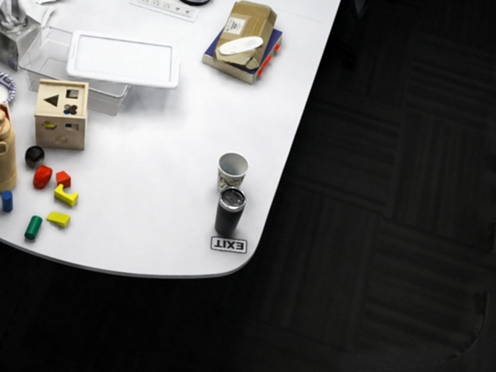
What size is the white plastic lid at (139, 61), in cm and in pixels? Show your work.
True size ≈ 34.0 cm
Edge pixels: (66, 52), (179, 67)
Size in pixels = sqrt((179 - 66)^2 + (67 - 52)^2) = 114 px
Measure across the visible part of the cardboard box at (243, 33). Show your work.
True size ≈ 15.0 cm
Edge pixels: (224, 26), (267, 42)
Size in pixels = sqrt((267 - 224)^2 + (42 - 26)^2) = 46 px
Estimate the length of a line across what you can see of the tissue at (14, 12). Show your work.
True size ≈ 8.0 cm
Edge pixels: (1, 3), (24, 18)
Size in pixels = sqrt((24 - 1)^2 + (18 - 3)^2) = 27 px
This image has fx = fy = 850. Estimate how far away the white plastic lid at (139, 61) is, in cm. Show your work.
Depth = focal length * true size / size in pixels = 850 * 34.0 / 114 = 253.5 cm
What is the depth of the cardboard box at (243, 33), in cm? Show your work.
Depth = focal length * true size / size in pixels = 850 * 15.0 / 46 = 277.2 cm
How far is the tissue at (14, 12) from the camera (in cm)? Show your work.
Depth = focal length * true size / size in pixels = 850 * 8.0 / 27 = 251.9 cm
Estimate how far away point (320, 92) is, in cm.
372.9
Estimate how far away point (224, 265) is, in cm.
225.8
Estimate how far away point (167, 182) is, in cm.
241.6
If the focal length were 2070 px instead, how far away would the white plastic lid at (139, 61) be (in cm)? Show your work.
Depth = focal length * true size / size in pixels = 2070 * 34.0 / 114 = 617.4 cm
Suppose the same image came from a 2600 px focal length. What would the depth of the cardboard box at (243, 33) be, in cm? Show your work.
Depth = focal length * true size / size in pixels = 2600 * 15.0 / 46 = 847.8 cm
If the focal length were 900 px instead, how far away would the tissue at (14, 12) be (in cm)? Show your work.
Depth = focal length * true size / size in pixels = 900 * 8.0 / 27 = 266.7 cm
